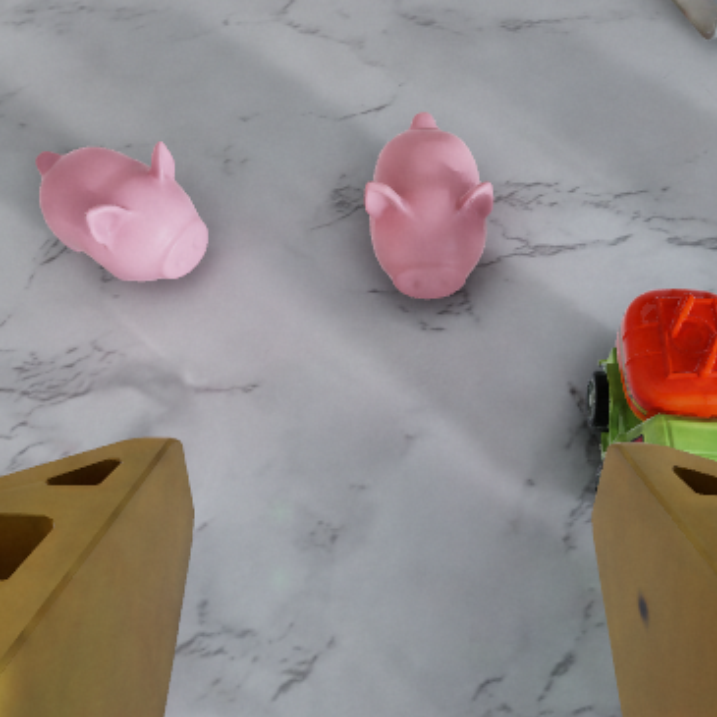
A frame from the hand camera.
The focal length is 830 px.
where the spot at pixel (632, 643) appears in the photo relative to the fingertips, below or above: Below
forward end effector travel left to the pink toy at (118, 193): 126 millimetres
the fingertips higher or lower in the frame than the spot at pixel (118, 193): Lower
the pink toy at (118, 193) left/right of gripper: Left
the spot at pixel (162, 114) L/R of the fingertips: Left
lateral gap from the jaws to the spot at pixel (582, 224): Right 55 millimetres
